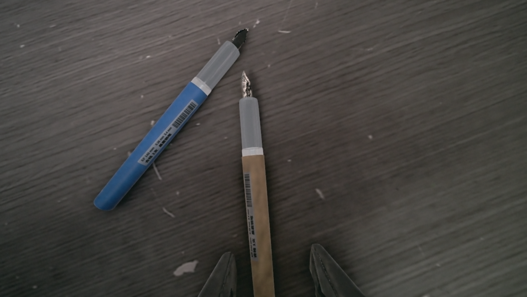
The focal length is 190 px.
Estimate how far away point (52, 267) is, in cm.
10.0
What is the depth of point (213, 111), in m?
0.110
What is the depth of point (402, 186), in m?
0.103
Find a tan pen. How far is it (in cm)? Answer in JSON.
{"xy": [258, 175], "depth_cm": 9.4}
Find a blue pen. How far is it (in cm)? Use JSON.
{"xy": [162, 137], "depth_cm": 9.9}
